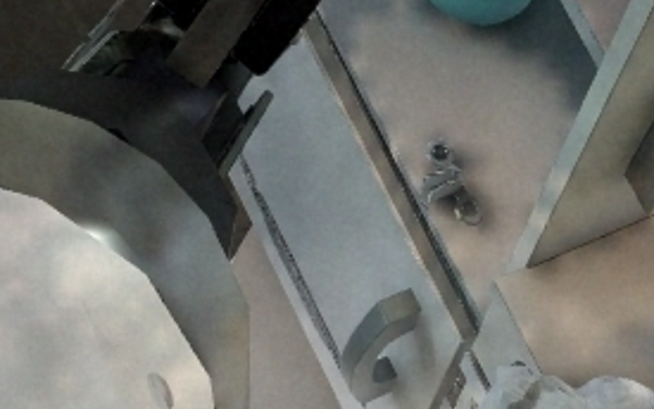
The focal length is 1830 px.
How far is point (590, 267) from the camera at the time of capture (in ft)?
2.263

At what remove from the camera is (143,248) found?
26.4cm

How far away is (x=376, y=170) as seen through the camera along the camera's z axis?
0.801 m

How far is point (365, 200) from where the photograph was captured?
0.831 meters

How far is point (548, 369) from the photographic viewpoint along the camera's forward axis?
0.673 m

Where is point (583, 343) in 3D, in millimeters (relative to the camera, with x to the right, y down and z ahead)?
(96, 52, 678)

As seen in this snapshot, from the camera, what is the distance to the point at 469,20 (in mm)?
816

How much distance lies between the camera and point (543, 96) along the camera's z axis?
2.666 ft

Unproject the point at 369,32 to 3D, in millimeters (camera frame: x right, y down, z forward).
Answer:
(19, -77, 818)

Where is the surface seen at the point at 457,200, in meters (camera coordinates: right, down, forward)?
(0.056, -0.002, 0.787)

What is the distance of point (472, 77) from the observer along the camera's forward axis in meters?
0.814

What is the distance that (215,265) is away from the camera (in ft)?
0.958
